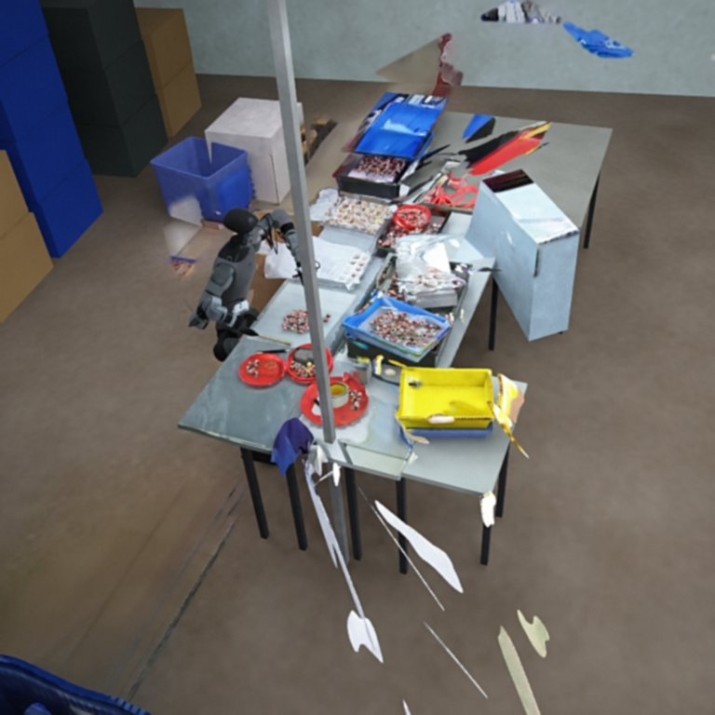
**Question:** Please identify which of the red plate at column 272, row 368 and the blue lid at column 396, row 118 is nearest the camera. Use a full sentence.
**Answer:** Of the red plate at column 272, row 368 and the blue lid at column 396, row 118, the lower depth value goes to the red plate.

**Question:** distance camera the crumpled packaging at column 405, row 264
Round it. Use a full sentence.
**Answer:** The image puts the crumpled packaging at column 405, row 264 at a depth of 3.3 m.

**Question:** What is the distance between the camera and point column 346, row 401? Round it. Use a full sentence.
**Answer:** From where the picture was taken, point column 346, row 401 is about 3.0 m away.

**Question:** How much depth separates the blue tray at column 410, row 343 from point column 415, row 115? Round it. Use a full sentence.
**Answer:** Relative to the camera, point column 415, row 115 is deeper than the blue tray at column 410, row 343 by 1.5 m.

